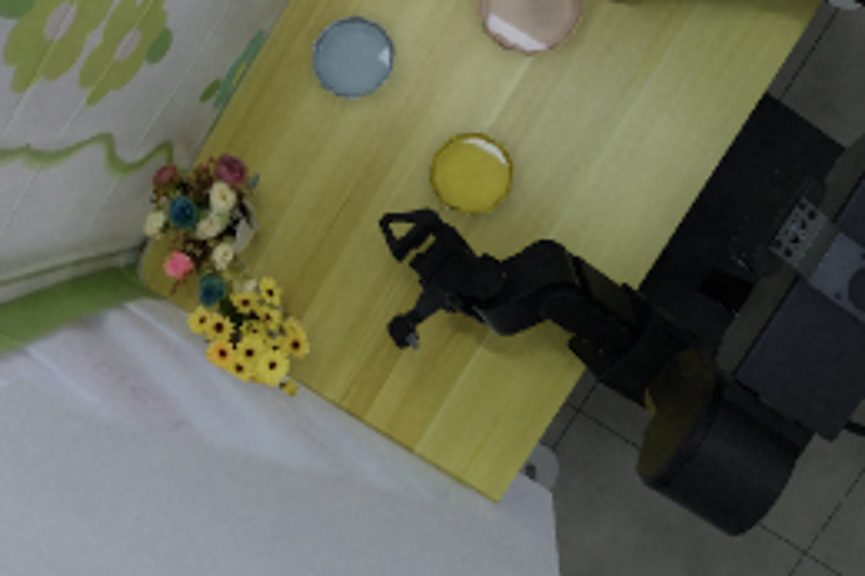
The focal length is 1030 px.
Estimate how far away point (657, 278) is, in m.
1.84
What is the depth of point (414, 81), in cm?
128.5
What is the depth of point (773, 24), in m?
1.26
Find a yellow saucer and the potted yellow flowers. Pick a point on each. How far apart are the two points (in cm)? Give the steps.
Yellow saucer: at (460, 174), depth: about 131.1 cm
Potted yellow flowers: at (237, 317), depth: about 124.8 cm
Offset in the image plane: about 33.5 cm
Depth offset = 131.1 - 124.8 = 6.3 cm
Total distance = sqrt(offset in the image plane^2 + depth offset^2) = sqrt(33.5^2 + 6.3^2) = 34.1 cm
